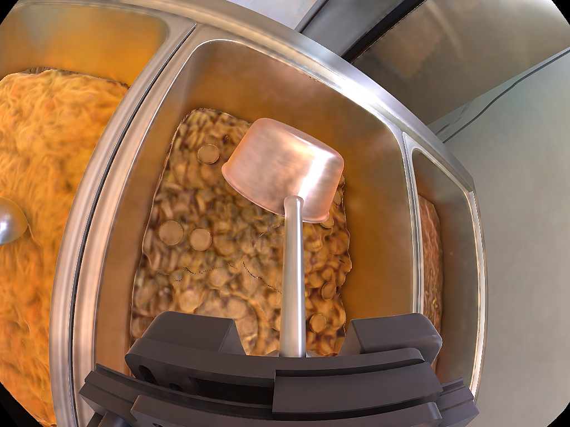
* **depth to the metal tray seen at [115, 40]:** 184 millimeters
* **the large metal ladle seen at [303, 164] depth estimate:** 190 millimeters
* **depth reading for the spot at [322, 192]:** 208 millimeters
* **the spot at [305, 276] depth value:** 322 millimeters
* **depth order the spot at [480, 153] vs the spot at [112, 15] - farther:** the spot at [480, 153]
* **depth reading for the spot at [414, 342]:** 38 millimeters
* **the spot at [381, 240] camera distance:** 308 millimeters
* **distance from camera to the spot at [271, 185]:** 194 millimeters
